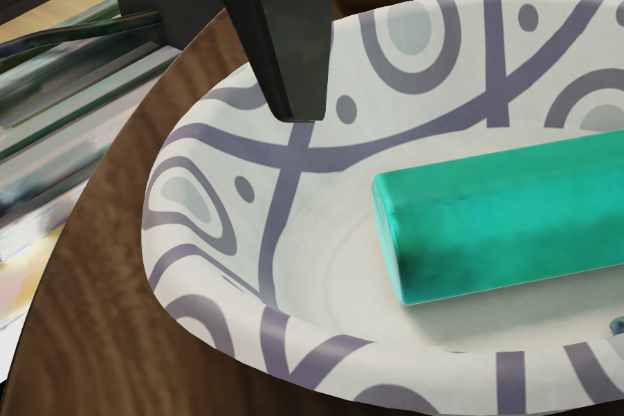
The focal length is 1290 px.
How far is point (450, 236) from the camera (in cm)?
26.9
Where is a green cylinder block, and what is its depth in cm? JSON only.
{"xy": [549, 233], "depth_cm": 27.1}
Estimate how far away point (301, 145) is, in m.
0.316
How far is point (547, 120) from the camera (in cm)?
32.9
